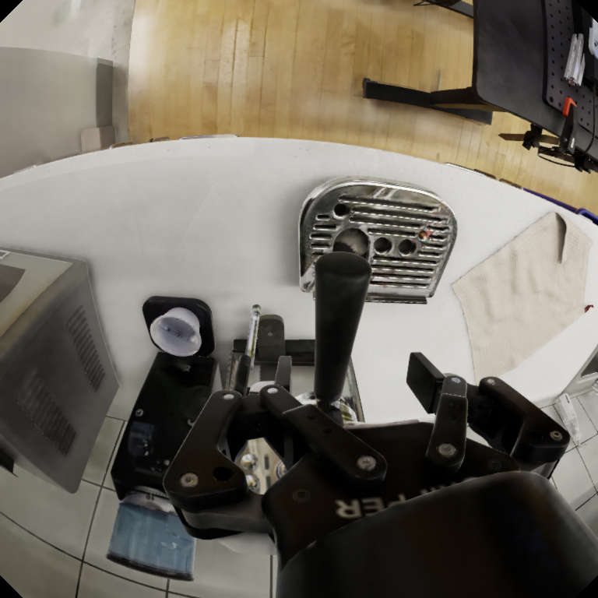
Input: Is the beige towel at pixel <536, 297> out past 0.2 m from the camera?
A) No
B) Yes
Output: B
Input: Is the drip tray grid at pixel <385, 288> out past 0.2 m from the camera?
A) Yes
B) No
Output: A
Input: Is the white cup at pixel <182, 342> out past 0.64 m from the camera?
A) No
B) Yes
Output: A
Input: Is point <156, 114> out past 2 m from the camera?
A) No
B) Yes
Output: A
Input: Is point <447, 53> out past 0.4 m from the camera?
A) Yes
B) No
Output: A
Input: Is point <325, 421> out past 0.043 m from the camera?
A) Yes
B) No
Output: A
